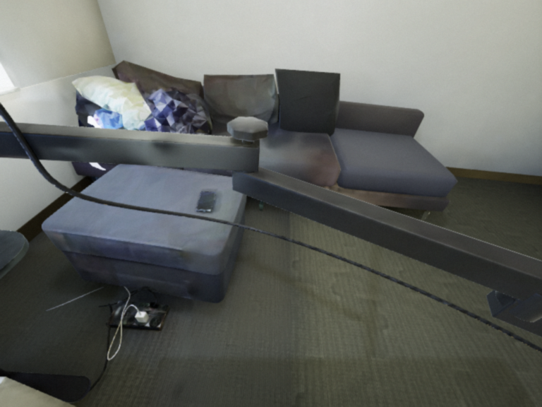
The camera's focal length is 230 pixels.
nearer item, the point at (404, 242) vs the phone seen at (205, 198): The point at (404, 242)
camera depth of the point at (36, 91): 137.3 cm
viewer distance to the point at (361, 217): 17.1 cm
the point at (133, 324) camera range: 106.1 cm
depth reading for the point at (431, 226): 16.7 cm
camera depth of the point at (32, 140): 17.6 cm
